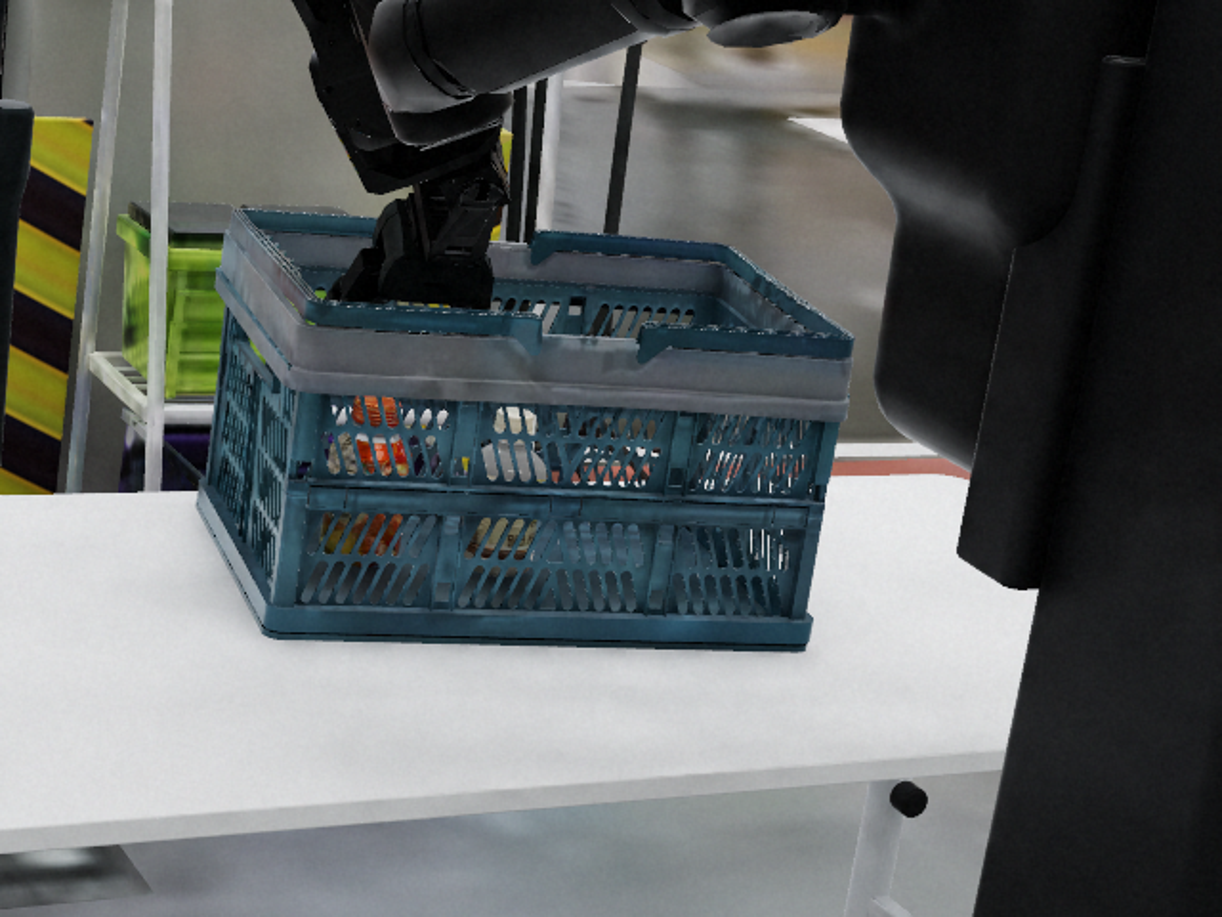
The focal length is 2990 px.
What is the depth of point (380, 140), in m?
2.06
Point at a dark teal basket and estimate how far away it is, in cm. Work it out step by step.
Location: (692, 558)
Edges: (212, 420), (832, 464)
Size in the image = sqrt((832 - 212)^2 + (464 - 420)^2) = 622 px
Real size ≈ 50.0 cm
Depth = focal length * real size / size in the image = 2990 * 50.0 / 622 = 240.4 cm
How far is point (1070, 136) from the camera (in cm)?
153.4
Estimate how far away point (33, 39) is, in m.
3.90
